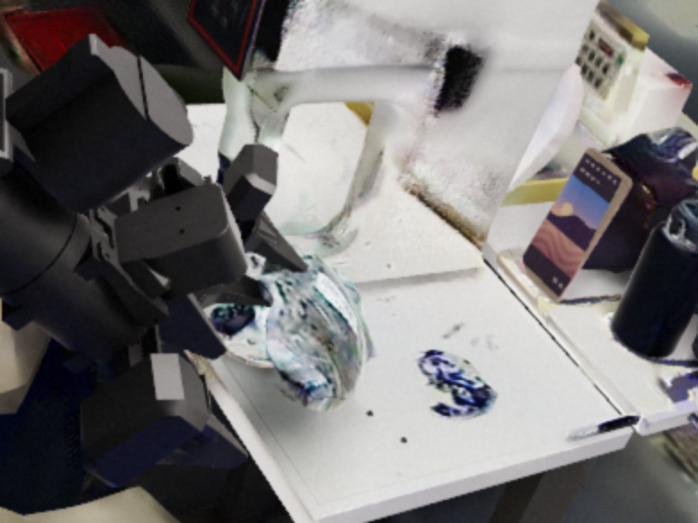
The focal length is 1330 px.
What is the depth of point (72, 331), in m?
0.664
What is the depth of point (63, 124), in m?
0.603
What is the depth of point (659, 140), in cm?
151.8
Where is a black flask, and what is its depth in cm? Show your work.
Position in the image: (657, 332)
Edge pixels: (630, 276), (695, 309)
Size in pixels = sqrt((695 - 630)^2 + (309 - 276)^2) = 73 px
True size: about 8.0 cm
Distance from the camera = focal length * true size / size in pixels = 1330 * 8.0 / 73 = 145.8 cm
